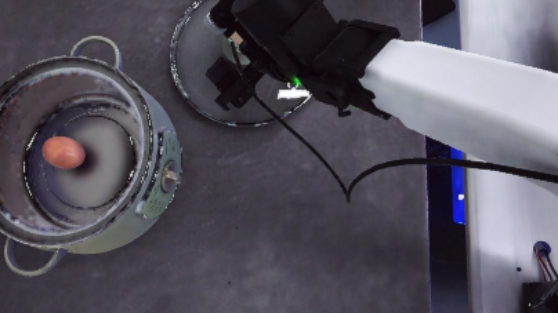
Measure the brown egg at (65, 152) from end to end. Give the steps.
Real size ≈ 5.3 cm
Opposite edges: (43, 152), (84, 152)
Size in the image = 84 - 43 = 41 px
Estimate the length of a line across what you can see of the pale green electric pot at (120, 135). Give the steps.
Real size ≈ 26.0 cm
Opposite edges: (26, 67), (116, 248)
Size in the image = √((116 - 26)² + (248 - 67)²) = 202 px
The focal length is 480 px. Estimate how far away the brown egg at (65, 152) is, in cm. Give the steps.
Distance from the camera = focal length · real size / size in the image = 480 · 5.3 / 41 = 62.0 cm
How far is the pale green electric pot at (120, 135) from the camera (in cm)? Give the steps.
Distance from the camera = focal length · real size / size in the image = 480 · 26.0 / 202 = 61.8 cm
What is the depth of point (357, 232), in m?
0.635
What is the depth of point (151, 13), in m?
0.761
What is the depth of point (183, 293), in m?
0.650
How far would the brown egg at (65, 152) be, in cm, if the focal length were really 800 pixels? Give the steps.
Distance from the camera = focal length · real size / size in the image = 800 · 5.3 / 41 = 103.4 cm
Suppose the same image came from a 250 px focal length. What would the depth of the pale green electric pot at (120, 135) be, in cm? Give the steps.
Distance from the camera = focal length · real size / size in the image = 250 · 26.0 / 202 = 32.2 cm
